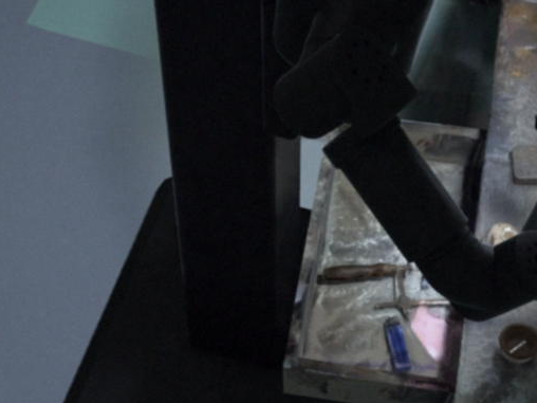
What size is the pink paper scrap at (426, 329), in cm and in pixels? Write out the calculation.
True size ≈ 8.6 cm
Edge pixels: (412, 316), (452, 353)
Apparent size = √((452 - 412)² + (353 - 316)²) = 54 px
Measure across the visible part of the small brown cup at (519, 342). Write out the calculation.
True size ≈ 5.9 cm
Edge pixels: (510, 323), (528, 359)
Apparent size = √((528 - 510)² + (359 - 323)²) = 40 px
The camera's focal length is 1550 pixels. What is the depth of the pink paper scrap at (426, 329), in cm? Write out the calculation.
Depth = focal length × true size / apparent size = 1550 × 8.6 / 54 = 246.9 cm
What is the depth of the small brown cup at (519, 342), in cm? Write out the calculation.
Depth = focal length × true size / apparent size = 1550 × 5.9 / 40 = 228.6 cm
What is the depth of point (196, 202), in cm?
235.7
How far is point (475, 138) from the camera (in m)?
2.453
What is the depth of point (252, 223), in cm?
235.4
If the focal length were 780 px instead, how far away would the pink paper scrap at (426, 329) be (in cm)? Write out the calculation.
Depth = focal length × true size / apparent size = 780 × 8.6 / 54 = 124.2 cm
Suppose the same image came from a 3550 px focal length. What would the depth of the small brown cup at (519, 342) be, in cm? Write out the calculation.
Depth = focal length × true size / apparent size = 3550 × 5.9 / 40 = 523.6 cm
